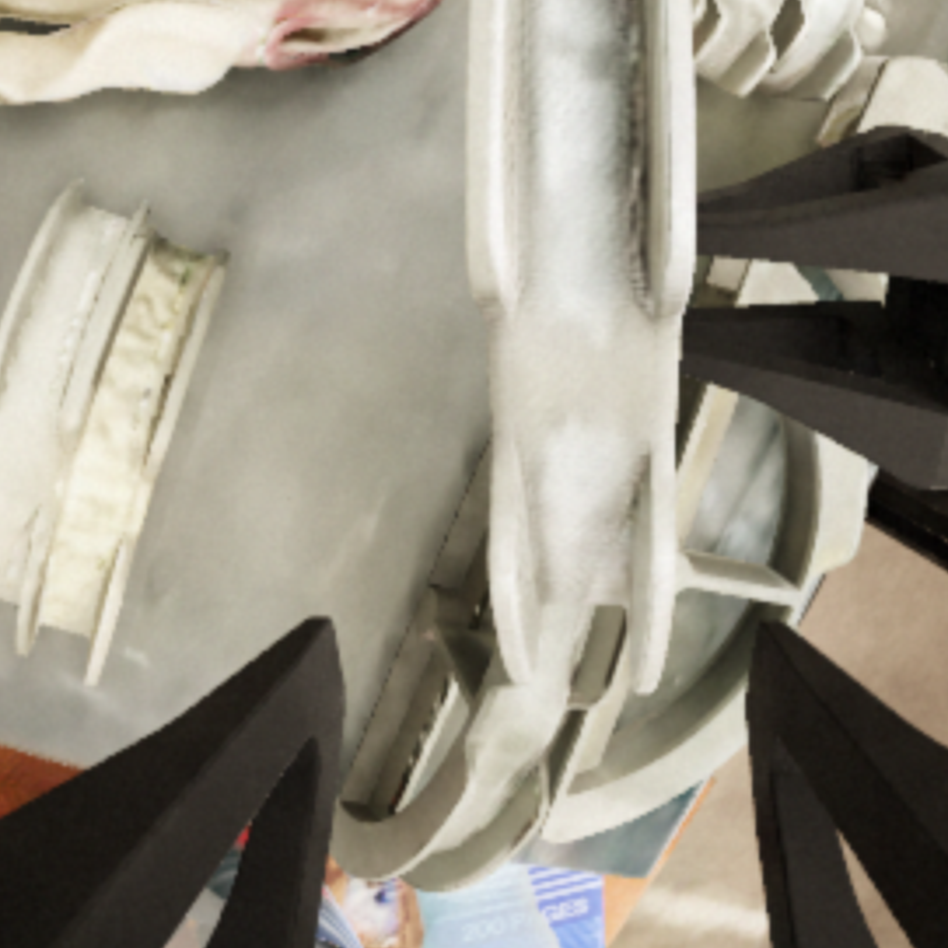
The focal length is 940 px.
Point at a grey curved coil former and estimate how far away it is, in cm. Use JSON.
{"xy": [592, 47], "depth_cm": 14.2}
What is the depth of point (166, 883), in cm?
6.1
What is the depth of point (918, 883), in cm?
6.1
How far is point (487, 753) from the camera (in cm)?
33.4
